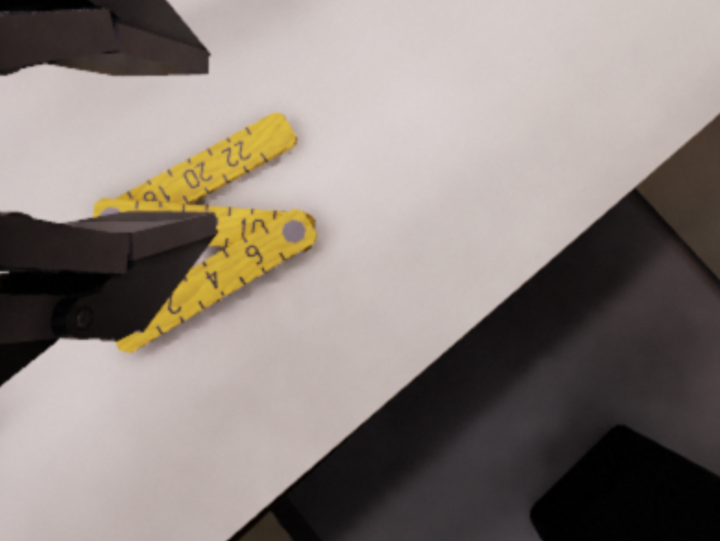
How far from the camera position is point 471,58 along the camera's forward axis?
0.275m

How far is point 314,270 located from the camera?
27.5 centimetres

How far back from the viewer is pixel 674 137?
0.264 meters

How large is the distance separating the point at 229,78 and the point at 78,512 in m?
0.203

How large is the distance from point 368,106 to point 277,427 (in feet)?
0.508

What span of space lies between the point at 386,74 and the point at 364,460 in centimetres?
48.5

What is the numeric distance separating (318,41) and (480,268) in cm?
13.9

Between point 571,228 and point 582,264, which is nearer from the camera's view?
point 571,228

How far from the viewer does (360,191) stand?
0.275 meters

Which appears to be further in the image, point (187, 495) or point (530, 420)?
point (530, 420)

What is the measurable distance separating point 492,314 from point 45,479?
474 mm

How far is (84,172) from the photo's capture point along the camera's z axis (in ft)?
0.942

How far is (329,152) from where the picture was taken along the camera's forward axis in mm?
278

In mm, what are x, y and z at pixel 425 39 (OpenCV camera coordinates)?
(34, -117, 278)

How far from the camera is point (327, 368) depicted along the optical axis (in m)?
0.271

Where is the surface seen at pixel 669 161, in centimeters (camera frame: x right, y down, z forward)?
(50.7, -17.6, 86.4)

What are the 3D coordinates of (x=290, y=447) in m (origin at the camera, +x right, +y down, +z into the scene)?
(-0.028, 0.077, 0.270)

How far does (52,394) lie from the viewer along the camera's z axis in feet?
0.921

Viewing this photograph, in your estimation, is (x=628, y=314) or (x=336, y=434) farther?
(x=628, y=314)

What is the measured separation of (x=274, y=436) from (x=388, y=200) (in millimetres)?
118

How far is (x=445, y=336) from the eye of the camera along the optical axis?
267mm
